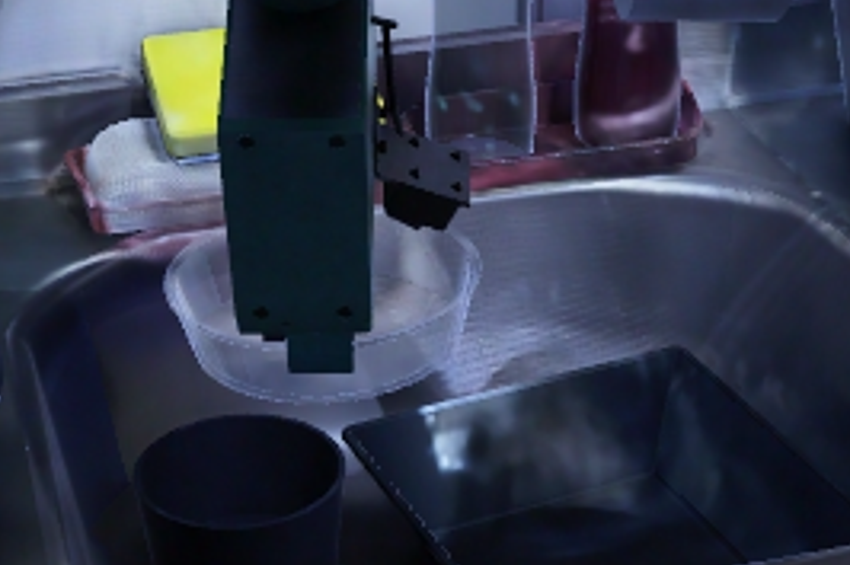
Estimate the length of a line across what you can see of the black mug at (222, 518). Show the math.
True size ≈ 9.1 cm
Edge pixels: (140, 518), (341, 518)
Size in pixels = 341 - 140 = 201 px
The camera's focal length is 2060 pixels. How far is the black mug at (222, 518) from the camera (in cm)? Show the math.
Distance = focal length * true size / size in pixels = 2060 * 9.1 / 201 = 93.3 cm
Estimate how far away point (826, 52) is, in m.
1.181
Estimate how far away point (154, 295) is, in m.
1.011
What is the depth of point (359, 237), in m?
0.639
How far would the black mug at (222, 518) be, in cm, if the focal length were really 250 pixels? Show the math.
Distance = focal length * true size / size in pixels = 250 * 9.1 / 201 = 11.3 cm
